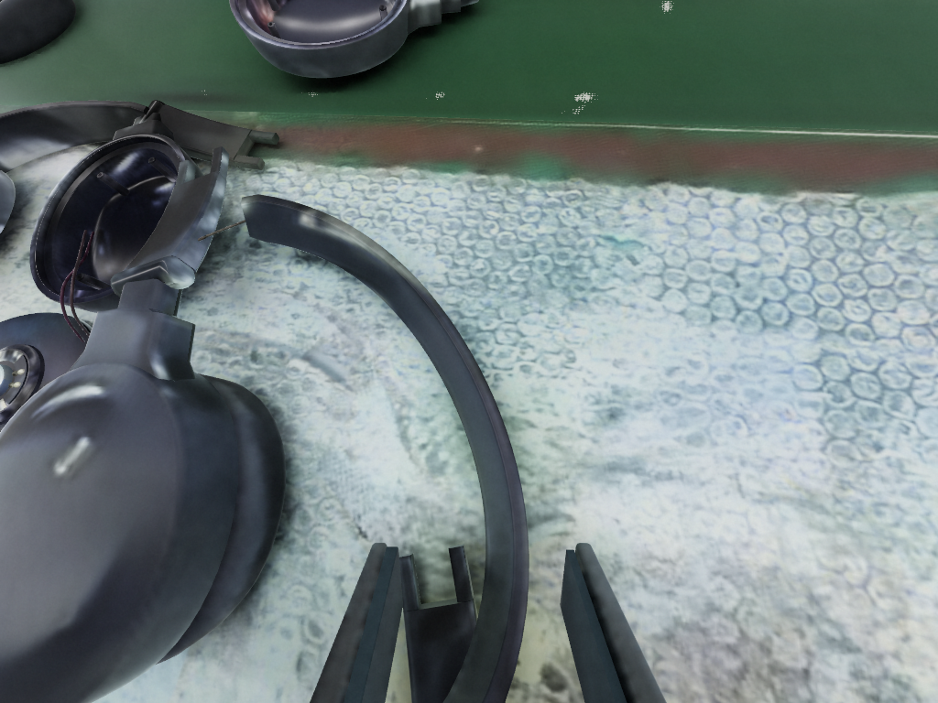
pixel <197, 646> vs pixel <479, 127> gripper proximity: Pixel <197, 646>.
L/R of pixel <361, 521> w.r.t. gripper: Left.
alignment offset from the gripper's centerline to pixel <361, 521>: Left 0.047 m and down 0.020 m.
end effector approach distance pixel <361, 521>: 0.039 m.
